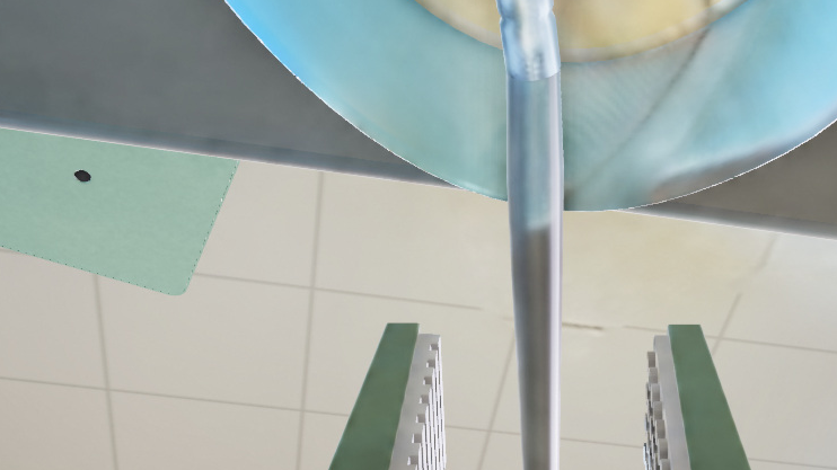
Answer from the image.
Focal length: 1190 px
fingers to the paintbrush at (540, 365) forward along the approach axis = 0.6 inches
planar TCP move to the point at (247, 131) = 2.1 inches left / 0.8 inches up
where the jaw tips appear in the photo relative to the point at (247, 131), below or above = below
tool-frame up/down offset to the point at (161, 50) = 1.5 inches up
